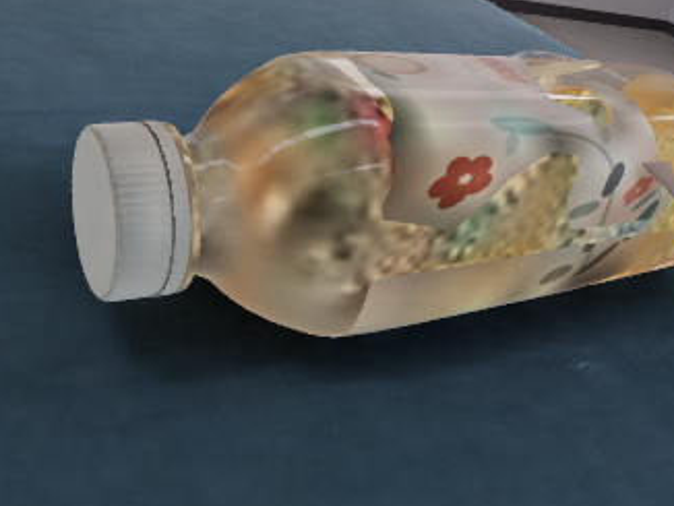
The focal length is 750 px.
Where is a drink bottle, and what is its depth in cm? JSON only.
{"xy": [311, 230], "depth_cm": 14.9}
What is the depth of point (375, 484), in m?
0.14
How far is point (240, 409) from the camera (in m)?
0.15
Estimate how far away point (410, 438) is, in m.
0.16
